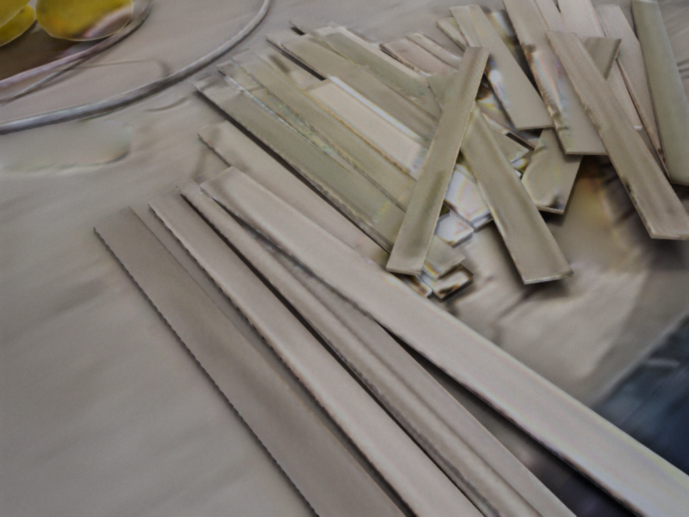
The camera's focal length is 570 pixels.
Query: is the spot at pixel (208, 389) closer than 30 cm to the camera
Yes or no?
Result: Yes.
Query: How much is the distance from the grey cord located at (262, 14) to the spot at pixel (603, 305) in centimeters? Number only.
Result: 24.6
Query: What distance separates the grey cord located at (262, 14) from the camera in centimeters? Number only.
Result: 32.0
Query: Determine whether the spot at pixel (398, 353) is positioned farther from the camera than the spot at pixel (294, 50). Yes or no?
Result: No.
